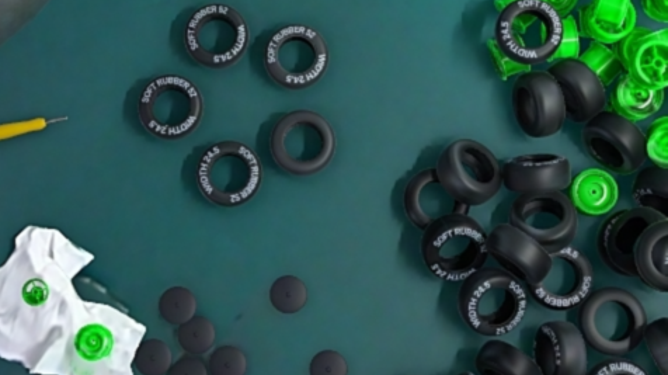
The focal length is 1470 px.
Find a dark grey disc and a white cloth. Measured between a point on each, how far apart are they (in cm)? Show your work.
Dark grey disc: at (194, 336), depth ≈ 110.3 cm
White cloth: at (0, 299), depth ≈ 111.5 cm
Gap in the image plane ≈ 14.9 cm
Depth gap = 111.5 − 110.3 = 1.2 cm
Distance = √(gap in the image plane² + depth gap²) = √(14.9² + 1.2²) = 14.9 cm
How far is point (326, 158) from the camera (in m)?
1.107
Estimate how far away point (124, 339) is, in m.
1.104
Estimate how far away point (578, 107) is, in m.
1.094
